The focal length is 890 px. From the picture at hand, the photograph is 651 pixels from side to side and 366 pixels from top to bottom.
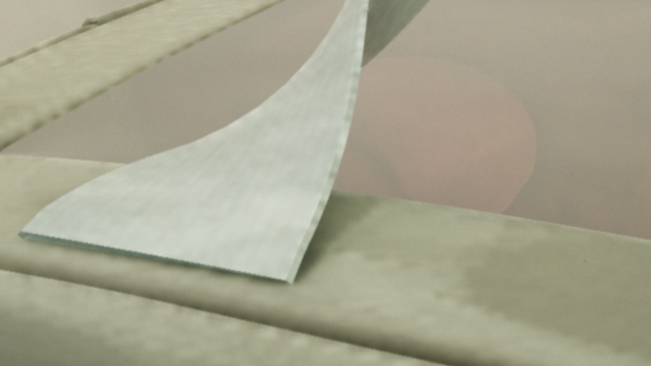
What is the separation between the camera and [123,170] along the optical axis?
0.08m

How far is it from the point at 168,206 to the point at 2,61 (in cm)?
7.0

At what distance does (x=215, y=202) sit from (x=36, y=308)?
0.01 meters

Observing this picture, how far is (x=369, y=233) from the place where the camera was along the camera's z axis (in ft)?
0.22

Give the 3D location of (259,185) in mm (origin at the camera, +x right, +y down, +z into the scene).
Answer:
(-5, 0, 68)

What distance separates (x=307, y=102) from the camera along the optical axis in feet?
0.24

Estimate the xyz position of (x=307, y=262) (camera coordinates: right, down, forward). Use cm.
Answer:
(-0.1, 0.6, 6.4)

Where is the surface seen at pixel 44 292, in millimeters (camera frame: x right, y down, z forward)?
(-20, 8, 63)

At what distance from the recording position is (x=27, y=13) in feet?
0.81

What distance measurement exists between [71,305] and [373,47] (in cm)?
5.1

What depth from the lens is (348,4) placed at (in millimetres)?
80

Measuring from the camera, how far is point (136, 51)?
0.13m

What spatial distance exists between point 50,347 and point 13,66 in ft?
0.23

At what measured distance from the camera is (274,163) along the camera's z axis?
70mm

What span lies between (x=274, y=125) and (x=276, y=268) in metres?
0.02

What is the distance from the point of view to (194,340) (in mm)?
58

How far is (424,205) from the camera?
2.87 inches
